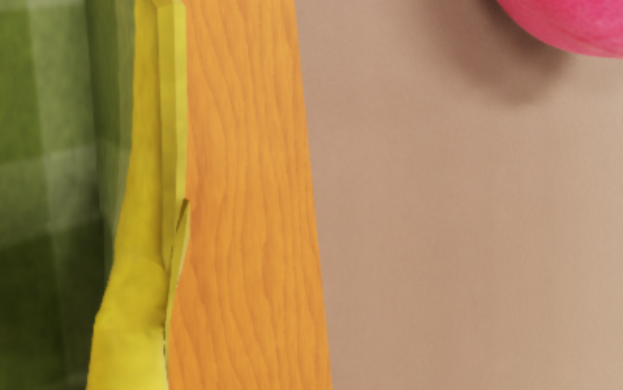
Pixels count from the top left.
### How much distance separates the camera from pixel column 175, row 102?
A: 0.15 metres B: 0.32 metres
A: 0.15 metres

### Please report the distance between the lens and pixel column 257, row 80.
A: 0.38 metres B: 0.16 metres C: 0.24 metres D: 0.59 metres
C: 0.24 metres

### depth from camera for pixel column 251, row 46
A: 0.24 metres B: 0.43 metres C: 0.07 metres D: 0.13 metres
A: 0.24 metres

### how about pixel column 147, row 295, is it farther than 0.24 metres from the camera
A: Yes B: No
B: No

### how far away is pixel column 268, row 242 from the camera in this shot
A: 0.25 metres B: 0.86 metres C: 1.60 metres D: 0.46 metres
A: 0.25 metres

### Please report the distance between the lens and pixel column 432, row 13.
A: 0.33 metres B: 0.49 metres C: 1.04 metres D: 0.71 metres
B: 0.49 metres

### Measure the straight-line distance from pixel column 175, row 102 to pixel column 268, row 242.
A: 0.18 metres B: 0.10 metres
B: 0.10 metres

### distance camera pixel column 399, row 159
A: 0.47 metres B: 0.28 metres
A: 0.47 metres

